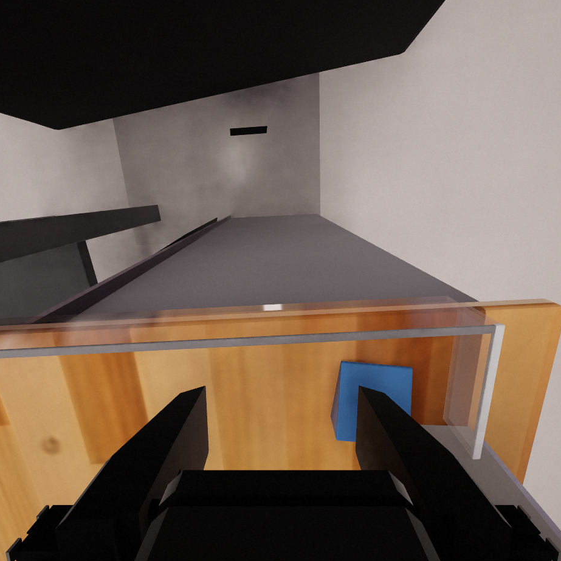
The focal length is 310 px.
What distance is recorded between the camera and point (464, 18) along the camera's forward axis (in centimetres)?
69.4

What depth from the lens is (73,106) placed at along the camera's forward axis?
61.2 cm

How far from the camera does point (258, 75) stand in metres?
0.658

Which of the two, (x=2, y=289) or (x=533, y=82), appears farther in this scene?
(x=533, y=82)

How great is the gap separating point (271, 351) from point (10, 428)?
122 millimetres

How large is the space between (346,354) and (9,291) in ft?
1.976

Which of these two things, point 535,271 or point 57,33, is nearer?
point 57,33

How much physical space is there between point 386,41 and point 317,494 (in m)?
0.789

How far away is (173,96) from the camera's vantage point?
0.675 m

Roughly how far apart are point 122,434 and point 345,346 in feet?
0.350

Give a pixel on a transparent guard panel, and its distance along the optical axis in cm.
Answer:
(20, 351), 10.0 cm

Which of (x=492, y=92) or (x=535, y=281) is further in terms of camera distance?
(x=535, y=281)

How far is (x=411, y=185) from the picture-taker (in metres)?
0.786

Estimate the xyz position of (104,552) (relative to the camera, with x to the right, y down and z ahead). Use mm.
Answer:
(-31, 48, 53)

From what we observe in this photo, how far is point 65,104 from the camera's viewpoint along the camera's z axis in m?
0.597

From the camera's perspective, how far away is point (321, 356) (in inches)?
5.04

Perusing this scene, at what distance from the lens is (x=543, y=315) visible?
125mm

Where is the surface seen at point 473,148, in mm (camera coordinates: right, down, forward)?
(467, -317, 765)
